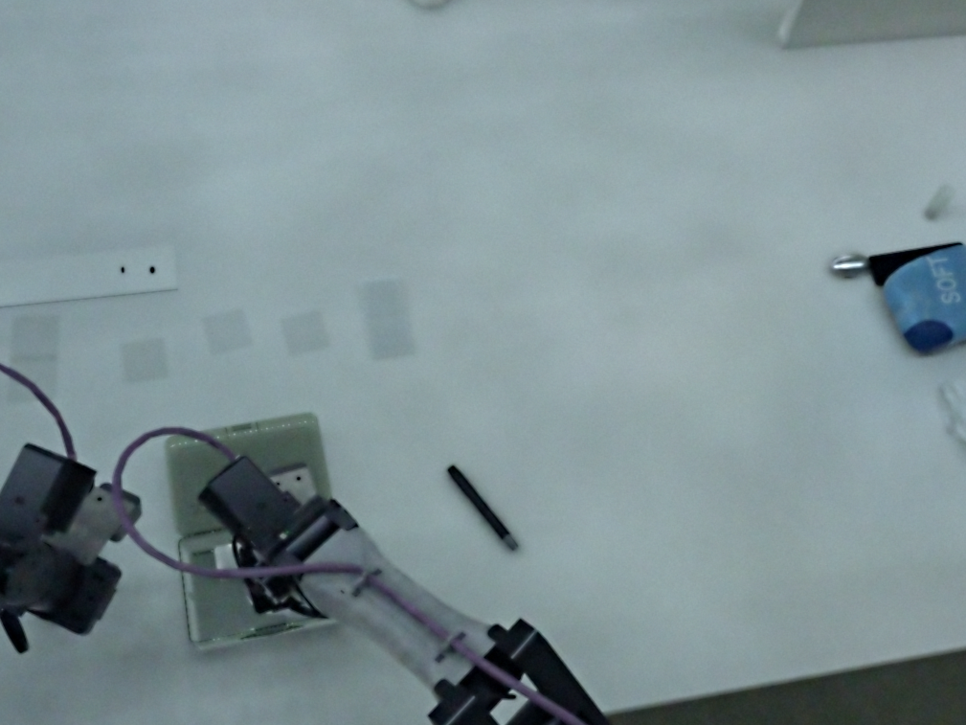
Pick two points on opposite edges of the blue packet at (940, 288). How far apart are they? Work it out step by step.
Physical span: about 11.8 cm
Edges: (925, 255), (965, 338)
Span in the image = sqrt((965 - 925)^2 + (338 - 255)^2) = 92 px
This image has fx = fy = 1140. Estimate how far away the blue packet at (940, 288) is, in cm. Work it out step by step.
Distance = focal length * physical span / span in the image = 1140 * 11.8 / 92 = 146.2 cm
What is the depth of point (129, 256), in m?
1.386
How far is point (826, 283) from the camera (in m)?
1.499
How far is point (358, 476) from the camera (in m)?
1.306
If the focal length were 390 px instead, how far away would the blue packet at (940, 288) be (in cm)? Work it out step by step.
Distance = focal length * physical span / span in the image = 390 * 11.8 / 92 = 50.0 cm
